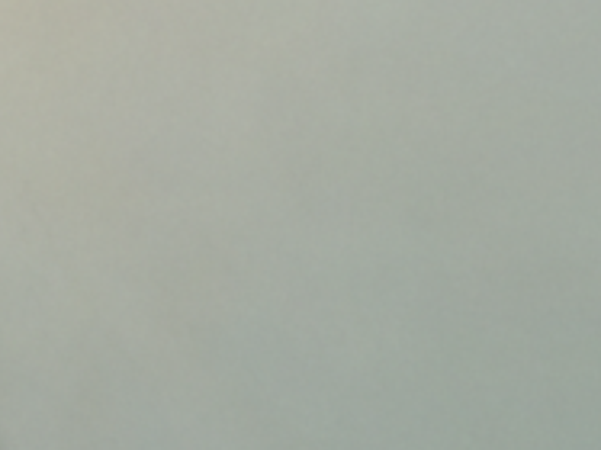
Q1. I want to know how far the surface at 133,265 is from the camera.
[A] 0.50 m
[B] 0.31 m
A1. A

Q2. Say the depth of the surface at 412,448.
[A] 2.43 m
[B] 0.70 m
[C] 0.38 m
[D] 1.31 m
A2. C

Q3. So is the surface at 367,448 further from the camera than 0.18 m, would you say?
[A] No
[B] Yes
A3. B

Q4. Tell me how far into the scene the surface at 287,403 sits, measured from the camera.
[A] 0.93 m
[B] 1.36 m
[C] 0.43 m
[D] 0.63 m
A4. C

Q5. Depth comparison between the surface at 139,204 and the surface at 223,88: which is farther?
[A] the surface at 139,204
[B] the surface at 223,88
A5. A

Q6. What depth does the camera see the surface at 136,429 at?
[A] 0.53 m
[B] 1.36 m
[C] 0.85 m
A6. A

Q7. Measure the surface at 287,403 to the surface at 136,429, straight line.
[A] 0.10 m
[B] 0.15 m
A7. B

